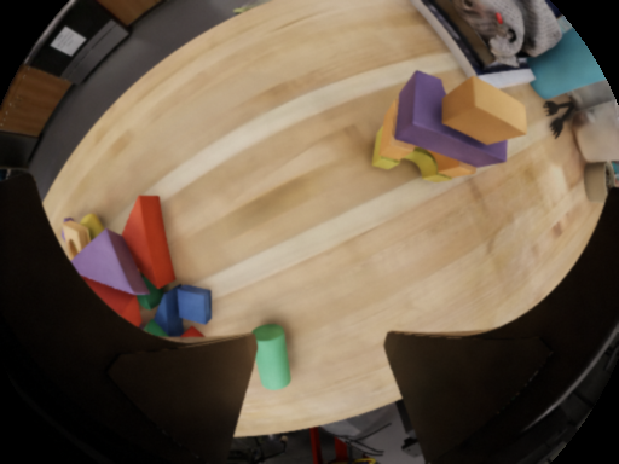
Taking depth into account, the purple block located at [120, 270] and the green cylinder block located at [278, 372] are 19.5cm apart.
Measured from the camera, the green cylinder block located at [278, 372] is 21.8cm away.
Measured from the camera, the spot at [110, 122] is 22.7cm away.
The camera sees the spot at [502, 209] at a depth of 21.8cm.
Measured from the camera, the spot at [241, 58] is 21.2cm away.
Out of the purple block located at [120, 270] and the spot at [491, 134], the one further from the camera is the purple block located at [120, 270].
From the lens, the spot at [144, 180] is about 23.4cm away.
